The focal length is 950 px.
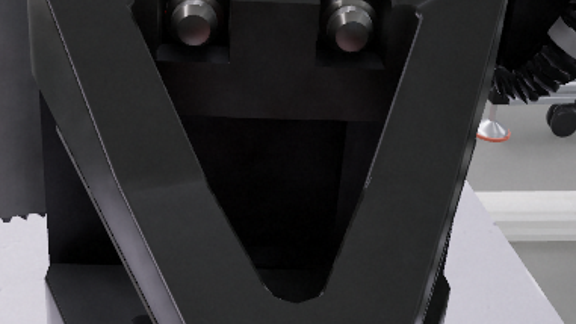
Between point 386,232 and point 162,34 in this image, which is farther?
point 162,34

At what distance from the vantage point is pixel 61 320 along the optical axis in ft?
0.480

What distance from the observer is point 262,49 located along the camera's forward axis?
0.413 ft

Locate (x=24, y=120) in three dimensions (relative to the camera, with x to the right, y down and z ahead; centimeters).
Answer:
(-4.7, -0.7, 16.8)

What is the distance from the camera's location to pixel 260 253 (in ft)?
0.543

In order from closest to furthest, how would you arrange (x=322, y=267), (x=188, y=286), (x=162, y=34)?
(x=188, y=286)
(x=162, y=34)
(x=322, y=267)

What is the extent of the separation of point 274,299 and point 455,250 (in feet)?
1.116

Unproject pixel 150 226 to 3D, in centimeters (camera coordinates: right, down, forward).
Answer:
(-1.4, 0.7, 9.7)

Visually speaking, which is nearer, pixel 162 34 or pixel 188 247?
pixel 188 247

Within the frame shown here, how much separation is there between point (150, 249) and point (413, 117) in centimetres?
3.6

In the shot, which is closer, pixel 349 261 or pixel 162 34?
pixel 349 261

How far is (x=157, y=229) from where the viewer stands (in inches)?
3.82

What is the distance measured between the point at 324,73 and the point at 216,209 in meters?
0.036

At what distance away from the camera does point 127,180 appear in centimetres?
10.2

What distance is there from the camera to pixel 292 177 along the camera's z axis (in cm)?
16.0

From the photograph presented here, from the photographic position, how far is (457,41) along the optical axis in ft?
0.397

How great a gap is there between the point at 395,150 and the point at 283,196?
56mm

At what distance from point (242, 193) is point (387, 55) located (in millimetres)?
44

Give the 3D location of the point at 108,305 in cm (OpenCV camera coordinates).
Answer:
(-2.8, 2.3, 14.9)

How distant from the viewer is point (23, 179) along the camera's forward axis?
174 mm

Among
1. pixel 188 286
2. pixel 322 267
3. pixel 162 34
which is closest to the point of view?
pixel 188 286

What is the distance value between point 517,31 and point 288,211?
9.0cm

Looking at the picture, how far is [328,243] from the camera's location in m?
0.166
